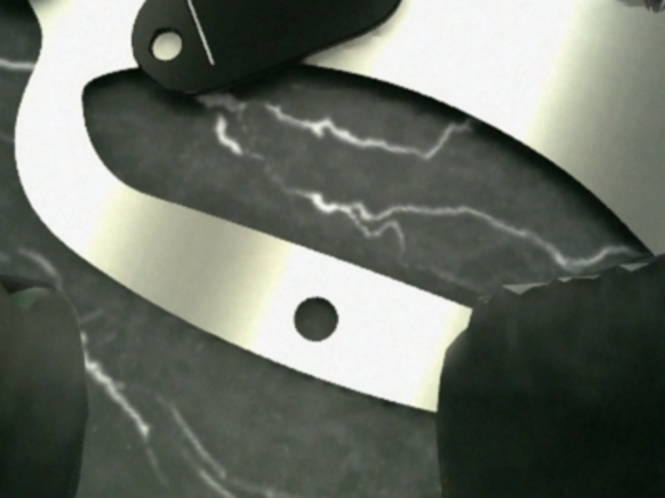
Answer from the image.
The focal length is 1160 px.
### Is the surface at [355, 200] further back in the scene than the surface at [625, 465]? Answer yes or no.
yes

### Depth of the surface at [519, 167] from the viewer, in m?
0.199 metres

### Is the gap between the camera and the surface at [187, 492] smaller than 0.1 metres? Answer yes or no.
no

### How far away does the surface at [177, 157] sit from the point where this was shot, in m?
0.202 metres

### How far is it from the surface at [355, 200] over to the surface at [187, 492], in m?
0.056 metres

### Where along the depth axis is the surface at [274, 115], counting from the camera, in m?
0.203 metres

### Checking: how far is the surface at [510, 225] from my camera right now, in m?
0.197 metres

